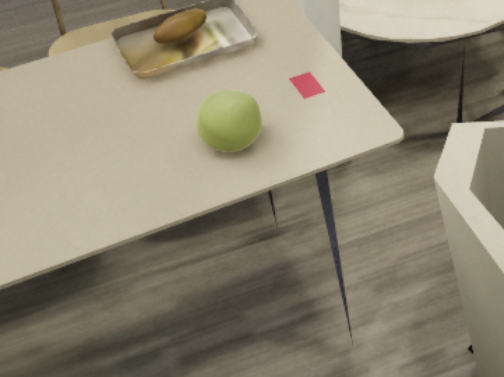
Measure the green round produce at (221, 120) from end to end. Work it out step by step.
Physical size ≈ 12.7 cm
Opposite edges: (197, 120), (262, 120)
Apparent size = 262 − 197 = 65 px
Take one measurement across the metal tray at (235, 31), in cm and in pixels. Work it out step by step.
Physical size ≈ 30.0 cm
Opposite edges: (121, 56), (247, 18)
Apparent size = √((247 − 121)² + (56 − 18)²) = 132 px
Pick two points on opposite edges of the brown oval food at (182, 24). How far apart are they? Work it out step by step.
Physical size ≈ 13.6 cm
Opposite edges: (153, 39), (205, 13)
Apparent size = √((205 − 153)² + (39 − 13)²) = 58 px
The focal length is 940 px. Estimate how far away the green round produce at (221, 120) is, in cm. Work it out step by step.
Depth = focal length × physical size / apparent size = 940 × 12.7 / 65 = 183.7 cm
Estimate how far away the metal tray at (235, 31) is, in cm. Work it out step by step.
Depth = focal length × physical size / apparent size = 940 × 30.0 / 132 = 213.6 cm
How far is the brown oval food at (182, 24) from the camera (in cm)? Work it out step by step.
Depth = focal length × physical size / apparent size = 940 × 13.6 / 58 = 220.4 cm
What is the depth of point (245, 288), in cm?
259.1
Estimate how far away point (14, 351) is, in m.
2.468
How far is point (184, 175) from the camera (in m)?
1.836
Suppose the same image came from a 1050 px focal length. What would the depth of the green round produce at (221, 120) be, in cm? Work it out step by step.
Depth = focal length × physical size / apparent size = 1050 × 12.7 / 65 = 205.2 cm
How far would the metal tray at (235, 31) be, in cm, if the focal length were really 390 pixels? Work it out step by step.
Depth = focal length × physical size / apparent size = 390 × 30.0 / 132 = 88.6 cm
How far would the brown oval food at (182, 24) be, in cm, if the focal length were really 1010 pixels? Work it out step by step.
Depth = focal length × physical size / apparent size = 1010 × 13.6 / 58 = 236.8 cm
